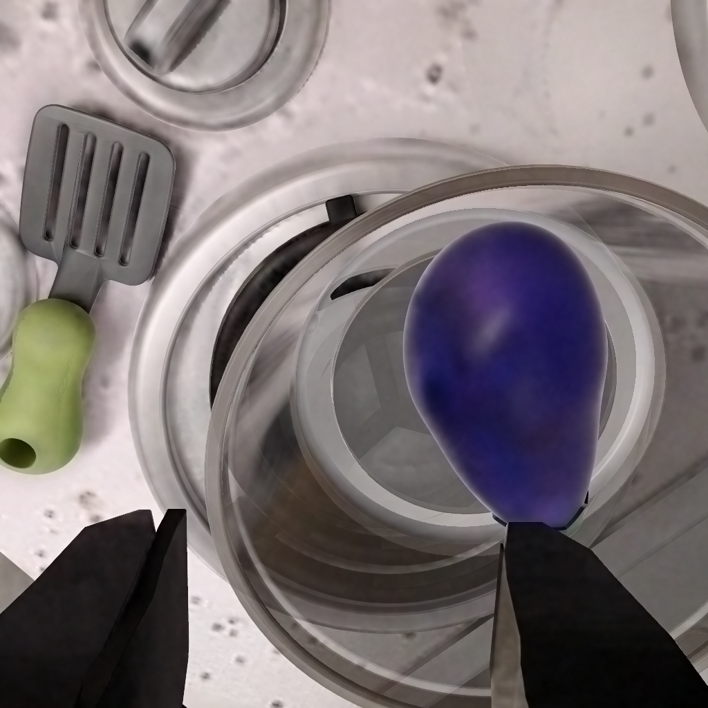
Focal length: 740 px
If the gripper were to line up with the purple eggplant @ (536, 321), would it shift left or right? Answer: right
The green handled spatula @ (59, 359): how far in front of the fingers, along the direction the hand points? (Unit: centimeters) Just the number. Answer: 7.3
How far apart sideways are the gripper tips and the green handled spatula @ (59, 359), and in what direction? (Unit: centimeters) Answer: left by 6.6
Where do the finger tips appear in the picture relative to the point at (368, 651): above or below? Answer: above
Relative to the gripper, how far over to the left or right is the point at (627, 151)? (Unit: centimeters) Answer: right by 6.8
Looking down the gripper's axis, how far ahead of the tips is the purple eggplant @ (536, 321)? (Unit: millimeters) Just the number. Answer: 34
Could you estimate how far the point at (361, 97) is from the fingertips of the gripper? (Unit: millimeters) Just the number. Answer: 112
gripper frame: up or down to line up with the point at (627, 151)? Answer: up
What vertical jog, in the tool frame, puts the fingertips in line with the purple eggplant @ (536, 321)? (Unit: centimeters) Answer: up by 2.4
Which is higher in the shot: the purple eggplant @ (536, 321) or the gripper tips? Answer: the purple eggplant @ (536, 321)
